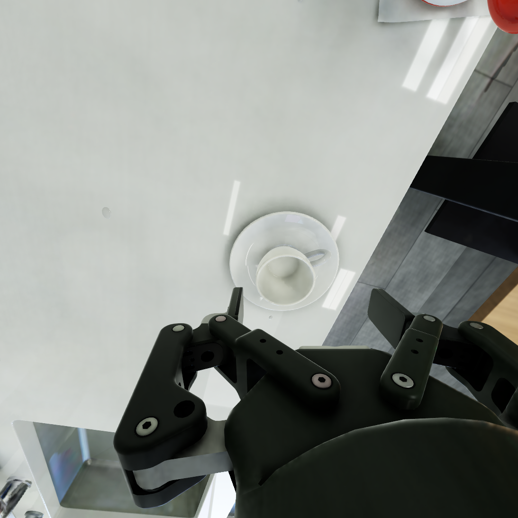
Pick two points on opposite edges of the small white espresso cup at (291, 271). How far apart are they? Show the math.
True size: about 6.1 cm
Edge pixels: (263, 256), (314, 284)
Size in pixels = sqrt((314 - 263)^2 + (284 - 256)^2) = 58 px
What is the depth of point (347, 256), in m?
0.300
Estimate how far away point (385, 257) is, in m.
1.295
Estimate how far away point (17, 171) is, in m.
0.246
